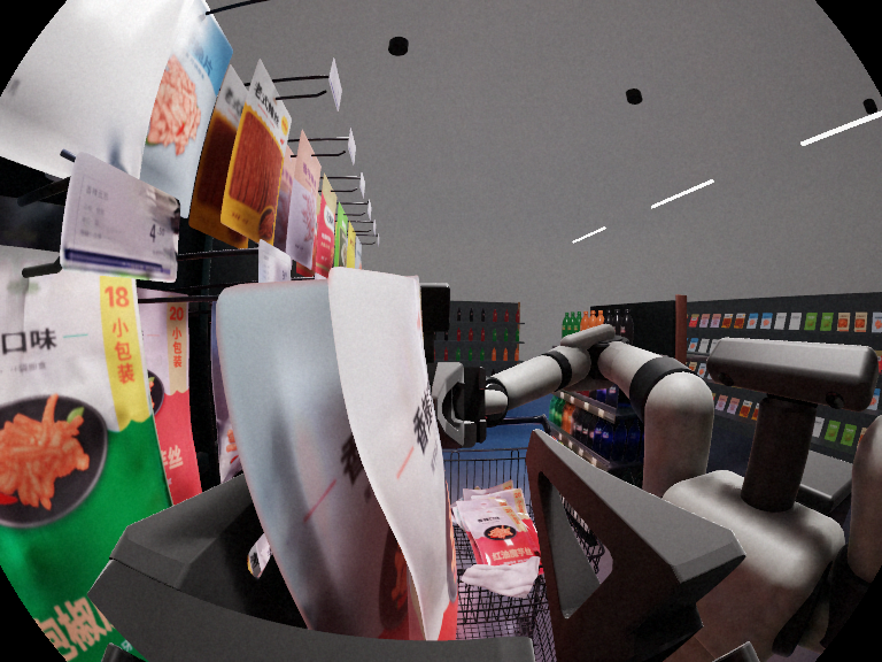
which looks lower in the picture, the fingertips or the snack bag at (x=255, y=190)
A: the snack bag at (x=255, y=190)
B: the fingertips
B

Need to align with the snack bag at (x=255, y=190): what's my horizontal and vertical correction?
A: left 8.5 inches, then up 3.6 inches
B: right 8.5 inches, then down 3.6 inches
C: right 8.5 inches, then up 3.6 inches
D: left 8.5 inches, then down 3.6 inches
A

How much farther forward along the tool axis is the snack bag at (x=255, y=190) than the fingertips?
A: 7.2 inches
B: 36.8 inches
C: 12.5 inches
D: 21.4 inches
C

